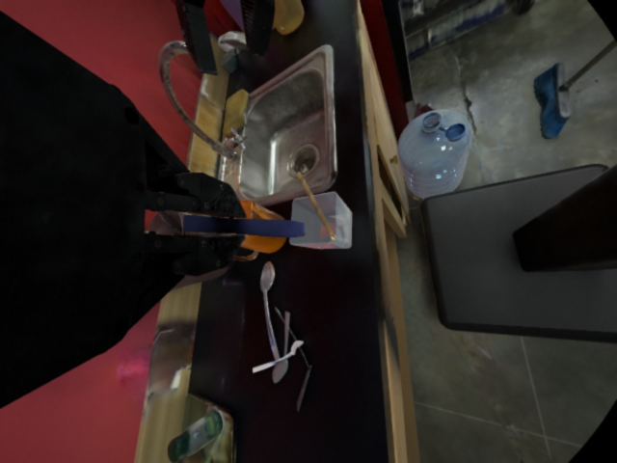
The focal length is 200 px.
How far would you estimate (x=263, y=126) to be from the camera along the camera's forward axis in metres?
0.650

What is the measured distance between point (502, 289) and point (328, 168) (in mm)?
811

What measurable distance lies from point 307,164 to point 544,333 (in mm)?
954

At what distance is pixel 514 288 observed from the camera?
712 millimetres

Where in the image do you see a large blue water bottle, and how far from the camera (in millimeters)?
[428,158], 781 millimeters

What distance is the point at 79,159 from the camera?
0.171 feet

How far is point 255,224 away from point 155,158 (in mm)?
113

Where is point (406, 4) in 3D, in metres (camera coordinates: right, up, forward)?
(0.510, 1.184, 1.050)

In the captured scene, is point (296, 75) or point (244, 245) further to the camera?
point (296, 75)

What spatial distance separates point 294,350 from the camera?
0.346 metres

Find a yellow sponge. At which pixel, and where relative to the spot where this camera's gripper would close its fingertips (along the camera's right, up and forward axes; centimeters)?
(236, 99), offset (-13.4, 37.7, 38.8)

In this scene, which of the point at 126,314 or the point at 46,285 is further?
the point at 126,314

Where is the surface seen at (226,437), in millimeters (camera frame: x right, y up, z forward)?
(-157, -393, 385)

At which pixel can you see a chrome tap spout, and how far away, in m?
[169, 51], 0.330 m

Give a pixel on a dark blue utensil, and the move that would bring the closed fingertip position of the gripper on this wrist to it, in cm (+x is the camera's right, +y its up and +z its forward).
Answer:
(258, 225), offset (2.3, 0.1, 1.3)

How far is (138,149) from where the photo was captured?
0.068m

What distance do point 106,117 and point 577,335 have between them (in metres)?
1.112

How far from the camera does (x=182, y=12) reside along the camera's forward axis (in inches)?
10.39

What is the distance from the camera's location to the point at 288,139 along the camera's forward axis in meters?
0.663

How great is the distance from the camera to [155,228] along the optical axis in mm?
452

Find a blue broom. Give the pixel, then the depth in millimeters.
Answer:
(547,83), 902 millimeters

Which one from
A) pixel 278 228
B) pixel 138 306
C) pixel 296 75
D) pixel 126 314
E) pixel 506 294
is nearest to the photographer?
pixel 126 314
